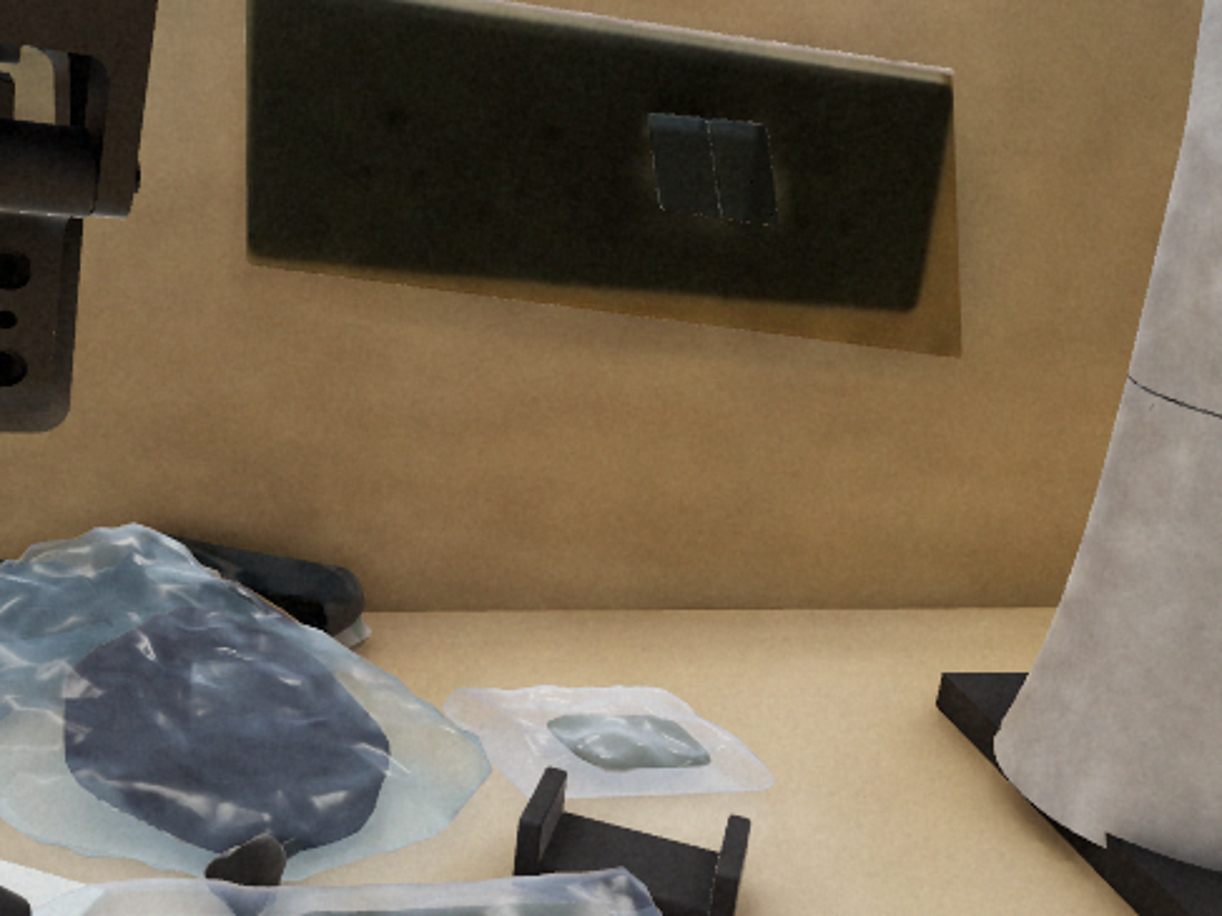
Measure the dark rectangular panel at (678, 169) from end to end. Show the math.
Real span ≈ 28.2 cm
Edges: (246, 112), (958, 206)
Span in pixels = √((958 − 246)² + (206 − 112)²) = 718 px
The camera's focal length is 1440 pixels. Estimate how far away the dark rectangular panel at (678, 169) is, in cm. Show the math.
Depth = focal length × real span ÷ span in pixels = 1440 × 28.2 ÷ 718 = 56.6 cm
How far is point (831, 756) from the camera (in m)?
0.518
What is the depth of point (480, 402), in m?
0.566
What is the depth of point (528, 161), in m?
0.534
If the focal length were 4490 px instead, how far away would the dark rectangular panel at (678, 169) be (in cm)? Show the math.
Depth = focal length × real span ÷ span in pixels = 4490 × 28.2 ÷ 718 = 176.3 cm
